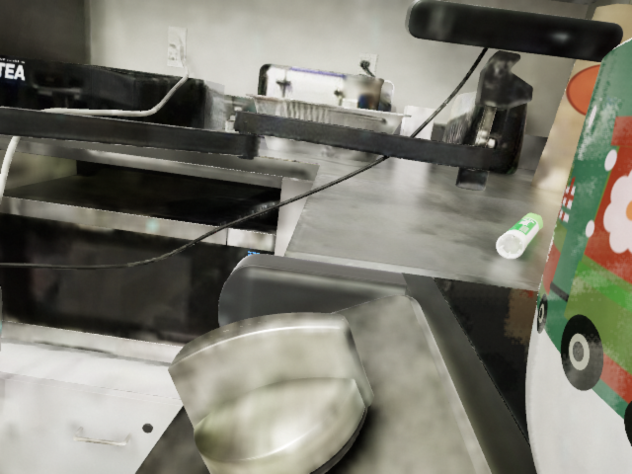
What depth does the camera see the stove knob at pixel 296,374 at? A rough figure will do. ~12 centimeters.
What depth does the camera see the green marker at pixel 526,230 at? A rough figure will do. ~32 centimeters.
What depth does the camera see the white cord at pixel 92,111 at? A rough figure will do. ~72 centimeters.
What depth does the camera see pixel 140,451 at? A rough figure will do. ~87 centimeters.
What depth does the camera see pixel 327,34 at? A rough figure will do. ~122 centimeters.
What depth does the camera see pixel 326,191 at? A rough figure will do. ~47 centimeters.
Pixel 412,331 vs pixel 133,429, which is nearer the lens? Pixel 412,331.
